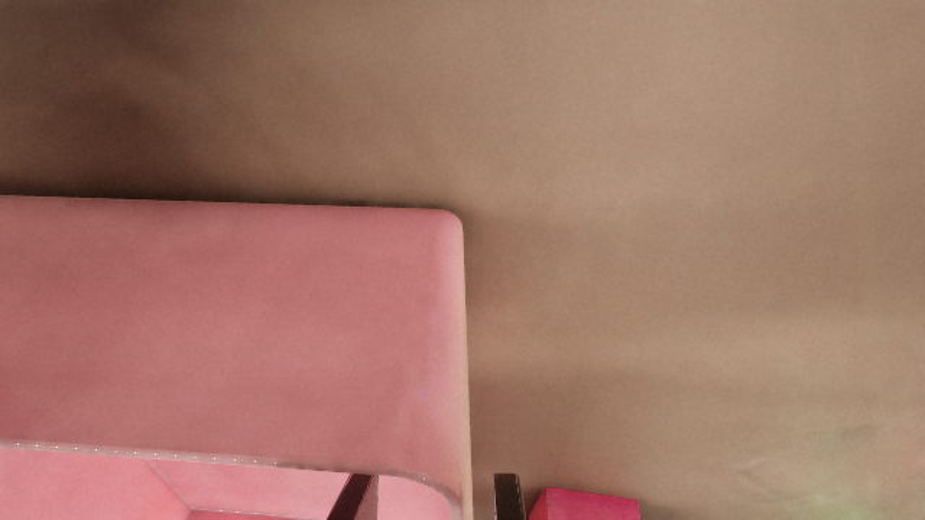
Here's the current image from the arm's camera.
To aim the arm at the spot at (808, 387), jog it 16.6 cm to the right and 1.0 cm up.
The Euclidean distance from the gripper fingertips to the spot at (208, 213) is 12.8 cm.
Along the camera's viewing axis, the spot at (808, 387) is 24.4 cm out.
